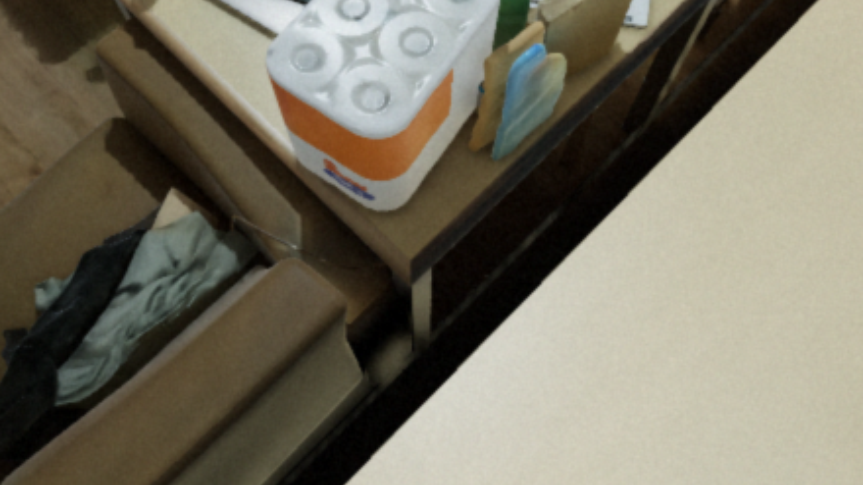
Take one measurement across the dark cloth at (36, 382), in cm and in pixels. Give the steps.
True span ≈ 38.8 cm
Edges: (7, 461), (86, 251)
Span in the image = sqrt((86 - 7)^2 + (461 - 251)^2) = 224 px
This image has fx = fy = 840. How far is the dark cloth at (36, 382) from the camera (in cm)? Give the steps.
Depth = focal length * true span / span in the image = 840 * 38.8 / 224 = 145.5 cm
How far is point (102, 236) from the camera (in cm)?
166.3
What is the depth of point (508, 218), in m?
2.139
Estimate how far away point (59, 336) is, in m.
1.446
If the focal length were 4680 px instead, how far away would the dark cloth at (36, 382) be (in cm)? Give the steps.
Depth = focal length * true span / span in the image = 4680 * 38.8 / 224 = 810.6 cm
